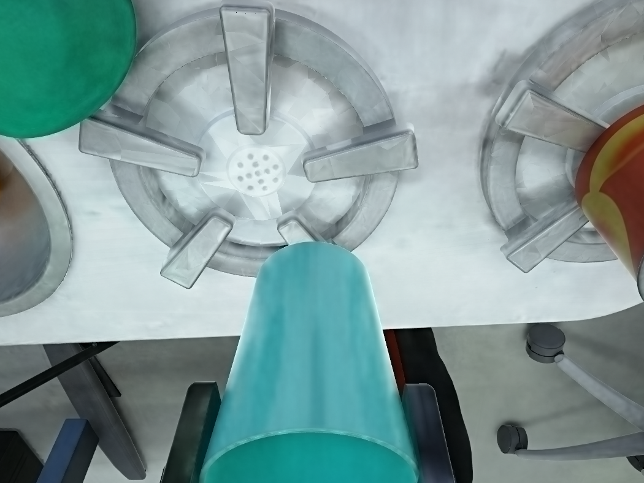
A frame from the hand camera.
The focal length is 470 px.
Query: How far off is the spot at (176, 140) from whoever took this picture in m? Tell me briefly.
Result: 0.195 metres from the camera.
Query: The spot at (137, 317) or the teal cup at (345, 433), which one's closer? Tell me briefly.
Result: The teal cup at (345, 433) is closer to the camera.
Query: Can you measure the teal cup at (345, 433) to the spot at (176, 140) in m? Tell me briefly.
Result: I get 0.148 metres.
Query: What is the Euclidean distance between the spot at (501, 162) and the spot at (137, 317) in m? Tell me briefly.
Result: roughly 0.226 metres
